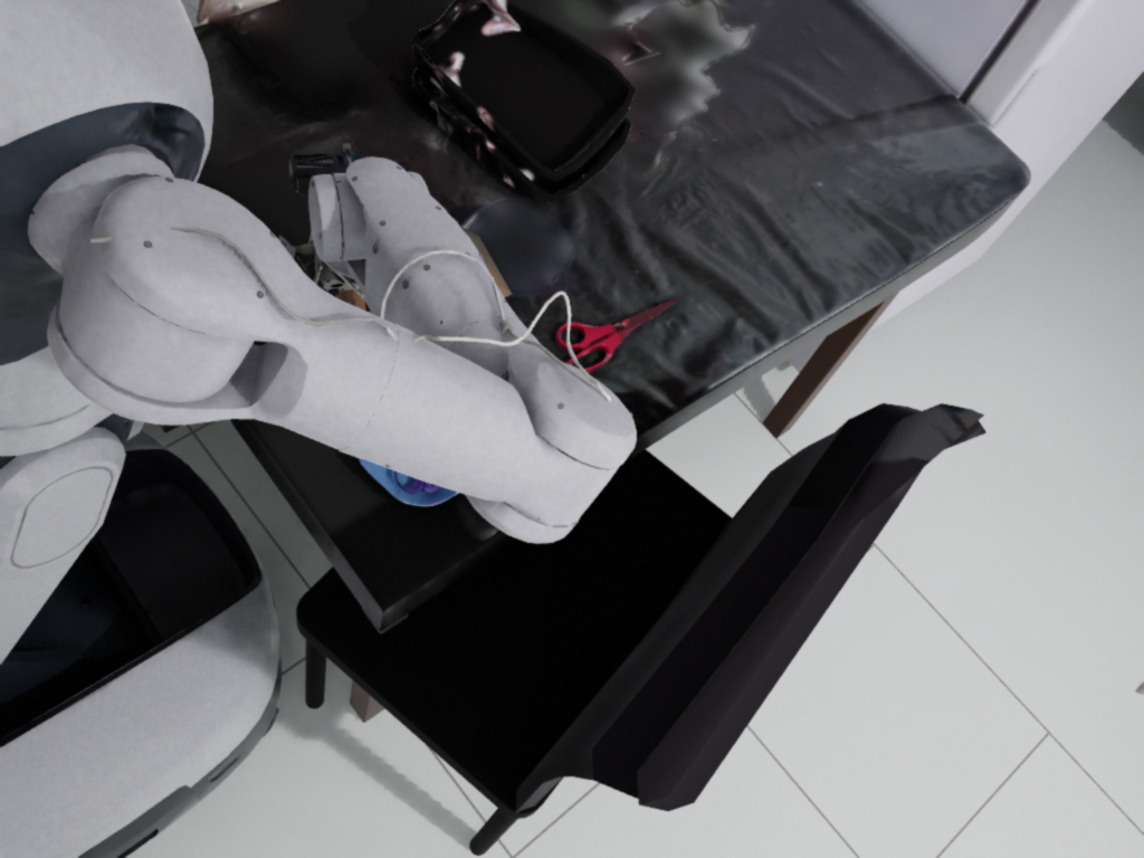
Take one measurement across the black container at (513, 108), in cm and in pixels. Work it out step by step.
Real span: about 27.4 cm
Edge pixels: (435, 21), (608, 163)
Span in the image = sqrt((608 - 435)^2 + (163 - 21)^2) = 224 px
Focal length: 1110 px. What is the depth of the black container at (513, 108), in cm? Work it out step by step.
Distance = focal length * real span / span in the image = 1110 * 27.4 / 224 = 135.8 cm
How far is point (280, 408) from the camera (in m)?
0.70
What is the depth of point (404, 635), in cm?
141.3
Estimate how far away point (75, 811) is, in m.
1.35
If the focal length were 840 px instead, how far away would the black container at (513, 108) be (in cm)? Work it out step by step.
Distance = focal length * real span / span in the image = 840 * 27.4 / 224 = 102.8 cm
